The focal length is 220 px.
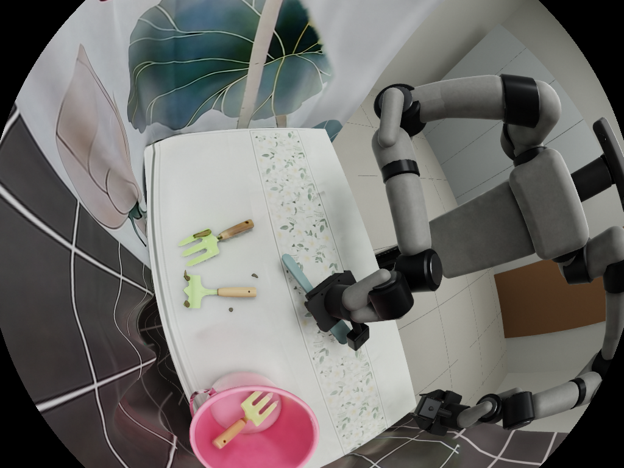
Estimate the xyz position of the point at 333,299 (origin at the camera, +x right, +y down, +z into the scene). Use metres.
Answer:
(0.033, 0.101, 0.336)

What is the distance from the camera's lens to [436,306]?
159.8 centimetres

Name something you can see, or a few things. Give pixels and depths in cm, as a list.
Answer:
- grey blue scrubbing brush (291, 262): 45.2 cm
- yellow green hand fork (251, 412): 33.5 cm
- green hand rake (195, 295): 41.5 cm

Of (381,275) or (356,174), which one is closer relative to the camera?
(381,275)

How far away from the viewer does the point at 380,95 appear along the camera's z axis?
0.337 meters

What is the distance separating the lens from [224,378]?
356 mm

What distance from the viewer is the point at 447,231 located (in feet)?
1.597

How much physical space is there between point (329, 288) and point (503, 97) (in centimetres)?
42.5

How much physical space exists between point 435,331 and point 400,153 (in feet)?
5.733

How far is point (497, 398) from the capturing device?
0.224m

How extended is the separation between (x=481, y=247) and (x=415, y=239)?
0.885ft

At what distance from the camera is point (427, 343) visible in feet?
4.772

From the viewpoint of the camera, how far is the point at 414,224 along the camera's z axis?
0.300m

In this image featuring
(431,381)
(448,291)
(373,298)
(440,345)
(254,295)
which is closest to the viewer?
(373,298)

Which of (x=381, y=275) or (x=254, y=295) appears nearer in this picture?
(x=381, y=275)

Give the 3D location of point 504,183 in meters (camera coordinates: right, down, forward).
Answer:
(0.398, -0.105, 0.334)

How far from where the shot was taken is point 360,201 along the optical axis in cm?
162.8

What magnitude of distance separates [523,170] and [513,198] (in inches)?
2.79
